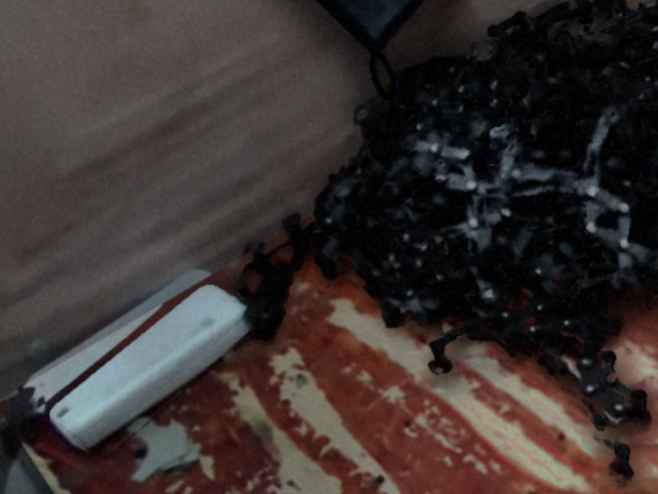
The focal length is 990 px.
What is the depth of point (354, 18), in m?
0.678
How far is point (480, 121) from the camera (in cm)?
67.1
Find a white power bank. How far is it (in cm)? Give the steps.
Position in the image: (81, 411)
Opposite edges: (69, 439), (236, 296)
Size in the image = sqrt((236 - 69)^2 + (439 - 296)^2) = 220 px
Real size: about 15.0 cm
Depth = focal length * real size / size in the image = 990 * 15.0 / 220 = 67.5 cm
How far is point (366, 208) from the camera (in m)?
0.676
